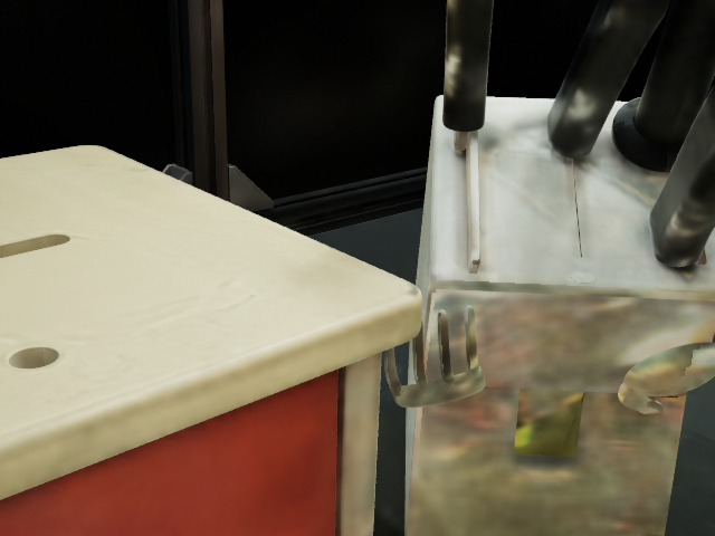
the toy fork at (446, 391) camera range (centimetres): 22.4
the black handled knife at (472, 70) depth value (centimetres): 22.2
point (174, 288) vs the toy kitchen knife at (588, 93) nearer camera: point (174, 288)
point (238, 504) depth (centimetres): 19.0
real distance the toy fork at (446, 391) to the black handled knife at (472, 70) (centimetres): 7.6
foreground pick, point (251, 353) vs the toy spoon at (655, 375): point (251, 353)
point (9, 216) depth from viewpoint (centimetres): 23.2
point (34, 216) depth estimate (centimetres): 23.3
